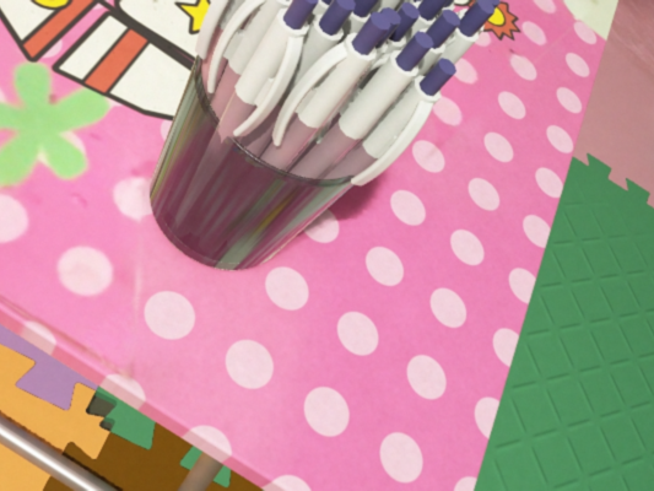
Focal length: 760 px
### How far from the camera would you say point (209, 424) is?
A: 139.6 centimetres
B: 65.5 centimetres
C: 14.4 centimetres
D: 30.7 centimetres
D: 30.7 centimetres

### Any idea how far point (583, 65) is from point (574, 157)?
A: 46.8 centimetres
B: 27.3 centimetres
A: 46.8 centimetres

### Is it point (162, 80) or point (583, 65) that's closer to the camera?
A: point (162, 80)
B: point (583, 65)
A: point (162, 80)

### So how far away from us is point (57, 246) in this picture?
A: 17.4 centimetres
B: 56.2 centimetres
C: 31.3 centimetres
C: 31.3 centimetres

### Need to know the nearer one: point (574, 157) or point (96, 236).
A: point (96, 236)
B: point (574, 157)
A: point (96, 236)

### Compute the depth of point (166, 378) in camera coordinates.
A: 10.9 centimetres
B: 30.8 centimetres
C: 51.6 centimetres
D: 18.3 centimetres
B: 30.8 centimetres

